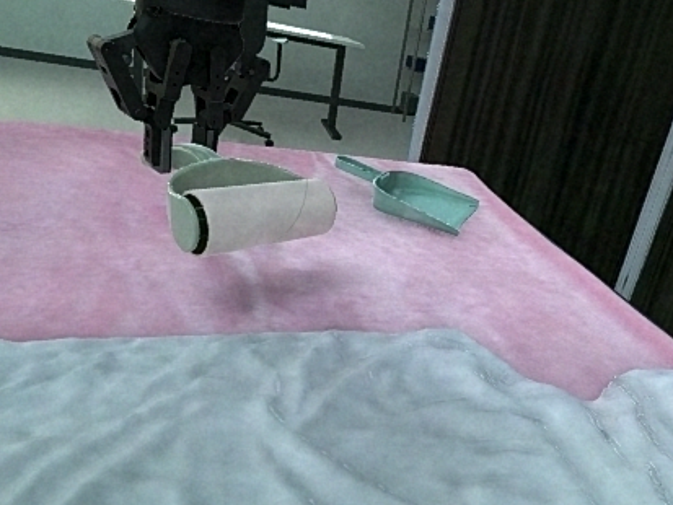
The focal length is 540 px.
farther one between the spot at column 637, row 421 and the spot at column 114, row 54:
spot at column 114, row 54
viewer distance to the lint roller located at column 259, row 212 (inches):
15.0
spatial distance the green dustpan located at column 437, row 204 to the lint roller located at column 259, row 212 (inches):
16.0
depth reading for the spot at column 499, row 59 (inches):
38.0
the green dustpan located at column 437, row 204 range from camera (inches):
29.1
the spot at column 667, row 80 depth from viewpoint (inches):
37.1
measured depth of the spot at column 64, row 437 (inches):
12.0
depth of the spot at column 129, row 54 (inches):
16.5
